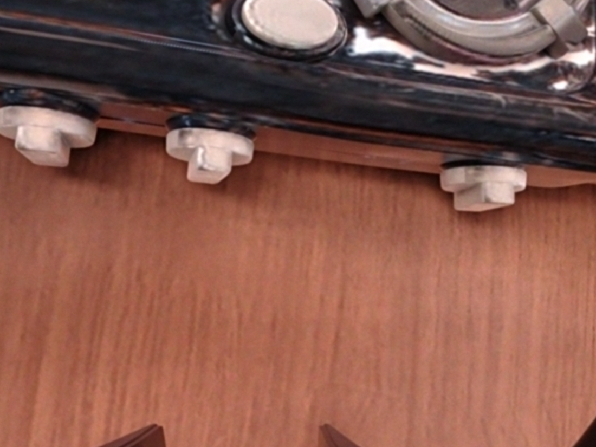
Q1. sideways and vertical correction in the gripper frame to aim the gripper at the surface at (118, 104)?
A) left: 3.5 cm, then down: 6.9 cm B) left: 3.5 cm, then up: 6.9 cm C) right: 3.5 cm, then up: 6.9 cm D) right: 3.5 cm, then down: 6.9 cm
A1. B)

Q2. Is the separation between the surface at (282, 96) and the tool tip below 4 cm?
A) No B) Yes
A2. A)

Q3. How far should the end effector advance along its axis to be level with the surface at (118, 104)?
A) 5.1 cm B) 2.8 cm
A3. A)

